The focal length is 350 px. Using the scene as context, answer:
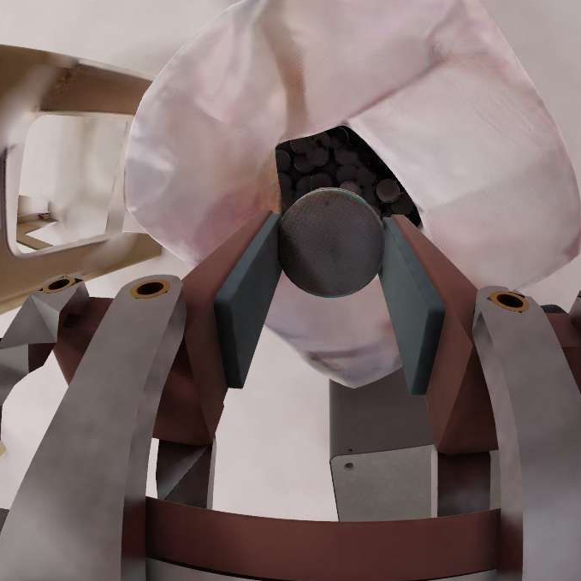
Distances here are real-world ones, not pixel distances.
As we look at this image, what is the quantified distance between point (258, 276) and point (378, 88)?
21.1cm

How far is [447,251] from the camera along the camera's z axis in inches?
11.30

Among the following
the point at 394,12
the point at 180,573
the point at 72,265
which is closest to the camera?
the point at 180,573

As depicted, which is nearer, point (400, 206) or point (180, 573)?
point (180, 573)

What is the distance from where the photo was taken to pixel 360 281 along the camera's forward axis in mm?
103

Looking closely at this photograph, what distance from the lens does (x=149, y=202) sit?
24.1 cm

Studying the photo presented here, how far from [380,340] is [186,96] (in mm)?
281

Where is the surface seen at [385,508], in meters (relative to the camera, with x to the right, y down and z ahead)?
(0.111, 0.270, 0.355)

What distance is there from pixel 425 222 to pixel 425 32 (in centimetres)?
17.3

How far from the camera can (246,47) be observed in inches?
7.32

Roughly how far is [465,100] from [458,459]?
0.217m

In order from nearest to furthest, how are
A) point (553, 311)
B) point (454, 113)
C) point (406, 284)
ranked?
point (406, 284) → point (454, 113) → point (553, 311)

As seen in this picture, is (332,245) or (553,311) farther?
(553,311)

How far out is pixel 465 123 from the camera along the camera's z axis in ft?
0.623

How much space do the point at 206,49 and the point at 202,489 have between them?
22.7cm

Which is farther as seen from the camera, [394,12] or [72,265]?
[72,265]

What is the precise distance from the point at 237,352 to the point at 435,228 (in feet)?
0.903

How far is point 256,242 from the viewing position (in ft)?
0.266

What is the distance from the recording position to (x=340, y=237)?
0.326 feet

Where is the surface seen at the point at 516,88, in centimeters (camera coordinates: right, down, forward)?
(13.1, -12.1, 14.8)

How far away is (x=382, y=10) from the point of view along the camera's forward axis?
0.151 meters

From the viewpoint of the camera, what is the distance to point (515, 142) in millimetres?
166

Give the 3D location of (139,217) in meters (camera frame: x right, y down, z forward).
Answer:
(-0.118, -0.055, 0.247)
